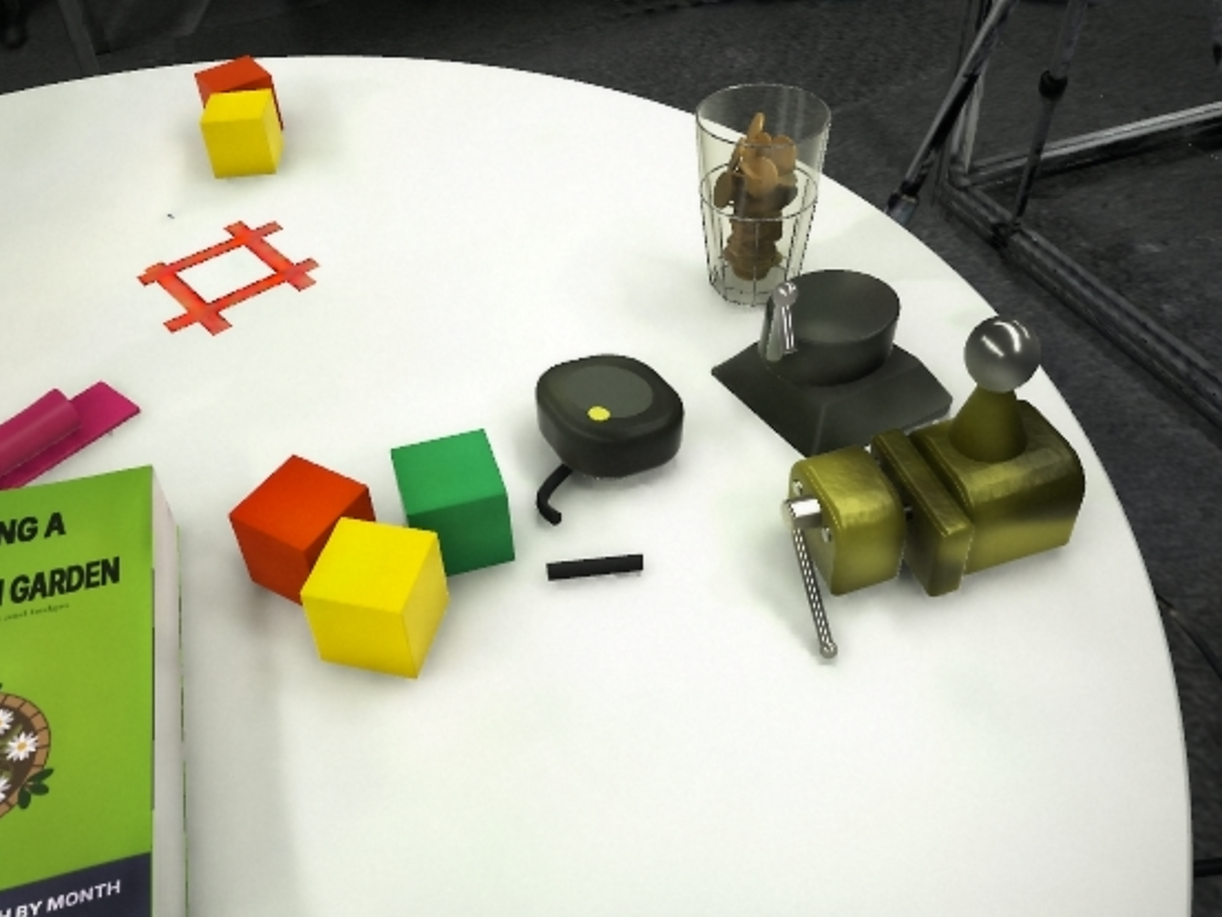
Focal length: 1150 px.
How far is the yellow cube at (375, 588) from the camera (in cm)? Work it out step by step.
True size ≈ 6.9 cm
Opposite edges: (361, 669), (387, 524)
Apparent size = √((387 - 361)² + (669 - 524)²) = 147 px
Distance from the camera = focal length × true size / apparent size = 1150 × 6.9 / 147 = 54.0 cm
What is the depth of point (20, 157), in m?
0.984
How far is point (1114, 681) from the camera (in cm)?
49.9
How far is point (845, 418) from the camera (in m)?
0.616
